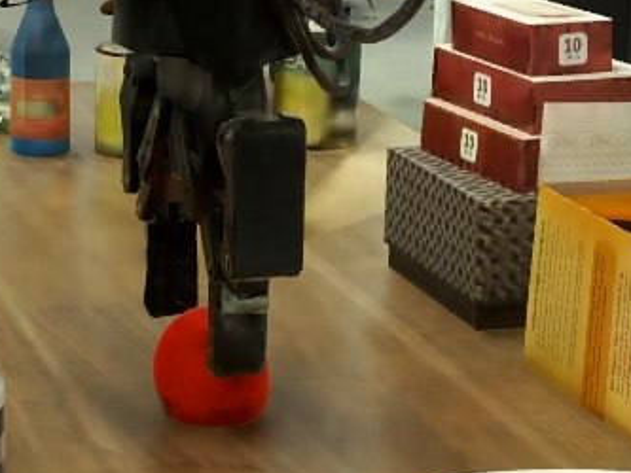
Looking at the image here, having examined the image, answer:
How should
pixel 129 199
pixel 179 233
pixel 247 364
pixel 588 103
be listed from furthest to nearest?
pixel 129 199 → pixel 588 103 → pixel 179 233 → pixel 247 364

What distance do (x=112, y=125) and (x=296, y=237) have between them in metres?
0.513

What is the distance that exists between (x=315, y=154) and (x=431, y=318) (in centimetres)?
32.9

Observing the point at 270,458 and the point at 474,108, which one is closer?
the point at 270,458

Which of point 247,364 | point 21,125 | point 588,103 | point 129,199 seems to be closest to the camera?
point 247,364

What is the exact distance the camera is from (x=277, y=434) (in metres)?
0.855

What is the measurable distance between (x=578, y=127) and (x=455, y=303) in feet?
0.363

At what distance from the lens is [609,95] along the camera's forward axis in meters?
1.001

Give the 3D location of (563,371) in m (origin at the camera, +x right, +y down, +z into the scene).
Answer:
(0.102, 0.056, 0.911)

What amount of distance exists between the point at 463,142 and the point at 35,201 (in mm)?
272

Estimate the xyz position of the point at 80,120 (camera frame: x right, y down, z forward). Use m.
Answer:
(-0.147, -0.073, 1.389)

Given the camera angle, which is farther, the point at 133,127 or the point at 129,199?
the point at 129,199

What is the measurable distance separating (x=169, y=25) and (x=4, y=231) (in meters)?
0.352

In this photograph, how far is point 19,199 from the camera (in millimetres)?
1191

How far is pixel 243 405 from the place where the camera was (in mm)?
856

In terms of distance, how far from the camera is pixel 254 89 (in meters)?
0.803

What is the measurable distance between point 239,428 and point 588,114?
215 millimetres

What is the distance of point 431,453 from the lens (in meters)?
0.841

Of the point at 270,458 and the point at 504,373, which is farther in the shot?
the point at 504,373

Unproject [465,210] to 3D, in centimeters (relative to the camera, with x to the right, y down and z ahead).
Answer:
(6.7, -1.1, 98.8)

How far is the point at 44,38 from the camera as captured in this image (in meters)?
1.269

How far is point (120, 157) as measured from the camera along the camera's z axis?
1291 mm

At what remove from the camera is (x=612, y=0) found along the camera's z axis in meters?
1.254
